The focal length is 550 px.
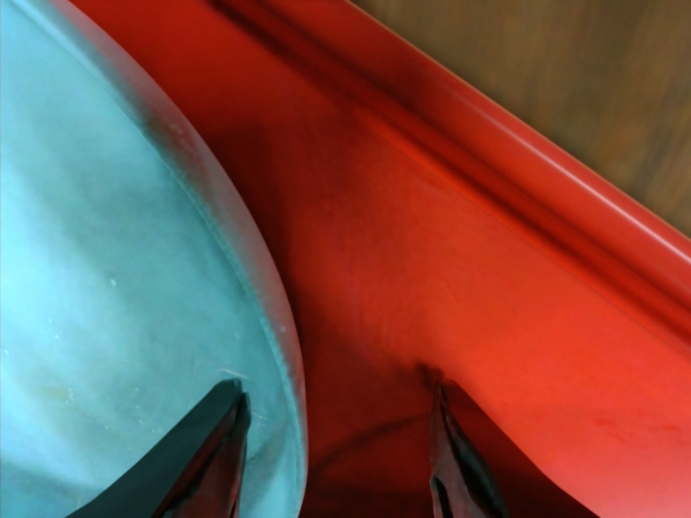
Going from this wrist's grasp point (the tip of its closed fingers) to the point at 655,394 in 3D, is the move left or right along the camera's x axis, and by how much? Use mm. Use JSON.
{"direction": "right", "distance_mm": 50}

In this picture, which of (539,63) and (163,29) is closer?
(539,63)

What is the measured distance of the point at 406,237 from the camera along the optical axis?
94 millimetres

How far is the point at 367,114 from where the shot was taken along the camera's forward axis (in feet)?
0.288

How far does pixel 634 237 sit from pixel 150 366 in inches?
4.31

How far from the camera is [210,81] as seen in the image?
9.8 centimetres

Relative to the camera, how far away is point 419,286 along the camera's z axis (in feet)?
0.319

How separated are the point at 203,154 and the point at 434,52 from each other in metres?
0.039

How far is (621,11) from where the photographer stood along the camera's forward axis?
0.231 ft

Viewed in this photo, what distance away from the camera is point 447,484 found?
0.272 feet

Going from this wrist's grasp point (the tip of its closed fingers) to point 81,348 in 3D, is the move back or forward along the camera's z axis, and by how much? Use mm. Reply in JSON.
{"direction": "forward", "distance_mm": 37}

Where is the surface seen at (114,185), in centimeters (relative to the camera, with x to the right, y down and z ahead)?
(-4.5, -1.4, 10.7)

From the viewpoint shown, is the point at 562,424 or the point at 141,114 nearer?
the point at 141,114

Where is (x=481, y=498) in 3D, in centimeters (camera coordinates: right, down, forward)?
(1.6, 2.8, 6.5)

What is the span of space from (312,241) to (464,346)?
0.111 ft

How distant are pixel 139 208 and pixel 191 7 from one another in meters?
0.039

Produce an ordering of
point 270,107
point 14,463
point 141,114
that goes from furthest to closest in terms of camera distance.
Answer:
point 14,463, point 270,107, point 141,114

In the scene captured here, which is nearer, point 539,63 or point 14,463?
point 539,63

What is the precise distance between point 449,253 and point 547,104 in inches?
1.08

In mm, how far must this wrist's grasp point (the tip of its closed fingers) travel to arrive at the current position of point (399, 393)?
15

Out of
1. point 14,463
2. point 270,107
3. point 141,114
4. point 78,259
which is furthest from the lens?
point 14,463

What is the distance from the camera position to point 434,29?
8.1cm

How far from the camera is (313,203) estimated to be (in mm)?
100

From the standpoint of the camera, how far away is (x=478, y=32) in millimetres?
79

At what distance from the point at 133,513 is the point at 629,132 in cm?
7.8

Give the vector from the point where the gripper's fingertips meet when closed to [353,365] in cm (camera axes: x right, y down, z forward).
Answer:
(0.3, -0.5, 1.2)

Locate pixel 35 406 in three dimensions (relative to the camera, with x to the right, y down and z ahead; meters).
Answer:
(-0.090, 0.043, 0.158)
